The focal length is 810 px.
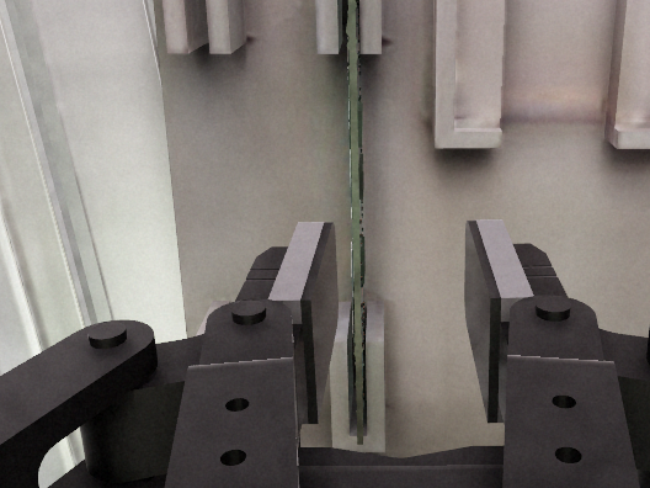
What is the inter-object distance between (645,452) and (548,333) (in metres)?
0.021

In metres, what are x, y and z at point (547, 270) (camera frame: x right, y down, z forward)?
(0.038, 0.005, 0.138)

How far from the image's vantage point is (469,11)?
198 mm

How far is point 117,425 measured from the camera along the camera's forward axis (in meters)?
0.111

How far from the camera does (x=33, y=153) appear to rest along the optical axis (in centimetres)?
23.8

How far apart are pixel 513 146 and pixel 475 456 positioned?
14.5cm

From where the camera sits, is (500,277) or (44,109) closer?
(500,277)

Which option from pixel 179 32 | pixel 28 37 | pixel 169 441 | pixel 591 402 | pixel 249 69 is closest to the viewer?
pixel 591 402

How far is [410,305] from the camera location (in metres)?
0.239

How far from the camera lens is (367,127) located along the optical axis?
22.0 cm

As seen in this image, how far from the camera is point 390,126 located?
0.720ft

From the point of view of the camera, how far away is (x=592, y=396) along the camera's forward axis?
0.084 m

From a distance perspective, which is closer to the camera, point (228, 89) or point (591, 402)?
point (591, 402)

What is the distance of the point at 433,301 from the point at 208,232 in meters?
0.069

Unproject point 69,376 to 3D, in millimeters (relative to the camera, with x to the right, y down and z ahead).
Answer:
(-32, 16, 104)

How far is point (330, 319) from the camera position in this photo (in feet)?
0.490

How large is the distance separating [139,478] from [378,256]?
0.129 meters

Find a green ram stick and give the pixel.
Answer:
(356,109)
